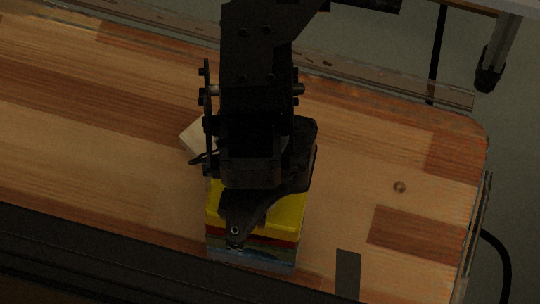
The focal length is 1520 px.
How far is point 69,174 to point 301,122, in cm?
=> 29.4 centimetres
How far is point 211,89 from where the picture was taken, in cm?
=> 74.4 centimetres
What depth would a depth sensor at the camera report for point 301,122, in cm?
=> 81.2 centimetres
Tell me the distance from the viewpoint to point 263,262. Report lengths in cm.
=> 101.6 centimetres
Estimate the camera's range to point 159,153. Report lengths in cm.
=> 106.4 centimetres
